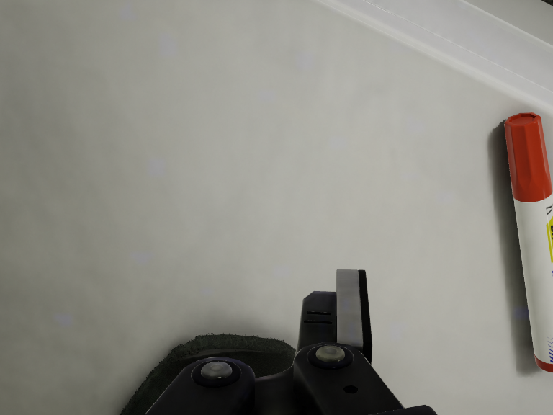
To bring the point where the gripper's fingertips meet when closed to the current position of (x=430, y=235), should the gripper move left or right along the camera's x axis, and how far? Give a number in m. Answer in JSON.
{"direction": "right", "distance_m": 0.030}

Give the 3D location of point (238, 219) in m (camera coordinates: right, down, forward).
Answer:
(-0.018, 0.006, 0.346)

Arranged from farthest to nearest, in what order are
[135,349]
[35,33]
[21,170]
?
[135,349], [21,170], [35,33]

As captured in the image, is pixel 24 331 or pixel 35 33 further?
pixel 24 331

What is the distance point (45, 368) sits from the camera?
1.295ft

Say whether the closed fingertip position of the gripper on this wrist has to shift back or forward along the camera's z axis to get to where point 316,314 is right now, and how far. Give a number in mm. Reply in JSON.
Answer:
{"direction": "back", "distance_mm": 19}

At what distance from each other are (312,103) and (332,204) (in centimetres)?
5.1

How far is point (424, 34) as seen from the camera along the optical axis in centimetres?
32.4

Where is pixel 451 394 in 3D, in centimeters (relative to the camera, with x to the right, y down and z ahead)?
(9.6, 10.2, 39.0)

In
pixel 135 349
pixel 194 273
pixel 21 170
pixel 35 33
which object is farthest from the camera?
pixel 135 349

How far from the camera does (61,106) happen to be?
324 mm

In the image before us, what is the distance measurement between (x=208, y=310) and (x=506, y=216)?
0.156 metres

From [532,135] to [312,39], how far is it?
102mm

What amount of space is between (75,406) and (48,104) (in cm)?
17.8

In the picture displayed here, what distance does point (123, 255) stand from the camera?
359 millimetres

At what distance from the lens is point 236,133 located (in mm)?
326

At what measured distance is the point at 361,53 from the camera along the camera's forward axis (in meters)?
0.306

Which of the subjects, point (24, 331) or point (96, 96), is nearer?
point (96, 96)

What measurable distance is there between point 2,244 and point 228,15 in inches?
6.37

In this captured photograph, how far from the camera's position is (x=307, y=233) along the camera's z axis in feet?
1.141

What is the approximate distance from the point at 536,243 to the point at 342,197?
91 mm

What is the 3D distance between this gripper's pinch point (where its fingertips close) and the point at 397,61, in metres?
0.166

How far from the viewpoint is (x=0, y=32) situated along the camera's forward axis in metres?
0.309

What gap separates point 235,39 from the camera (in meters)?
0.306

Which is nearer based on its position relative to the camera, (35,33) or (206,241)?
(35,33)

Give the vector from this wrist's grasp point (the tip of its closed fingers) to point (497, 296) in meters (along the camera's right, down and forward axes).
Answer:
(0.067, 0.022, 0.195)

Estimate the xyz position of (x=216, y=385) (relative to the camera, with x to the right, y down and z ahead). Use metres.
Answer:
(-0.009, 0.027, 0.111)
